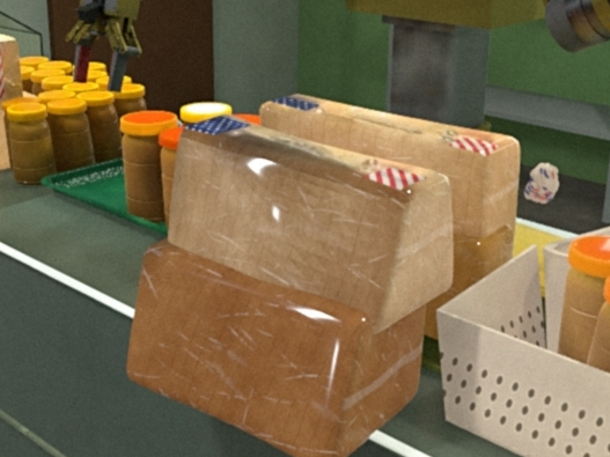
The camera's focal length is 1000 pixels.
the yellow capped jar at x=31, y=140 or the surface at x=399, y=218 in front = surface at x=399, y=218
d(the surface at x=399, y=218, the yellow capped jar at x=31, y=140) (centimeters) = 75.9
camera depth of the surface at x=416, y=5 (centimeters) = 165.3
nearest to cam (the surface at x=94, y=175|the surface at x=211, y=316) = surface at x=211, y=316
depth at the surface at x=239, y=140 (centimeters) = 97.1
the surface at x=521, y=427 depth value (centimeters) = 84.0
